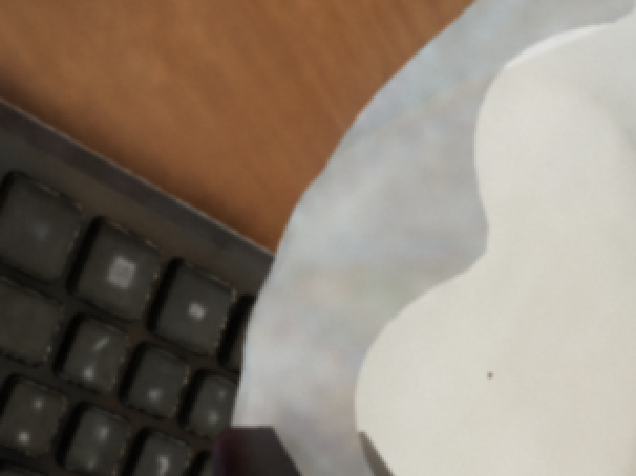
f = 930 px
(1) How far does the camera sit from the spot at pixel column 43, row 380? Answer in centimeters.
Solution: 20.5 centimeters.
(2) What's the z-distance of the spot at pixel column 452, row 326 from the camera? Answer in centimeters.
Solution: 13.4 centimeters.
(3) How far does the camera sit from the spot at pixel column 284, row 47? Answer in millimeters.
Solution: 259 millimeters.
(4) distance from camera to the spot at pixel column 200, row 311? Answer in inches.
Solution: 9.0 inches.
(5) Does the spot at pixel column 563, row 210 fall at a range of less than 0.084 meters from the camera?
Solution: Nope.
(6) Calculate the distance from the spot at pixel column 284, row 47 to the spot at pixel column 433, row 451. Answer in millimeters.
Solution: 151 millimeters.
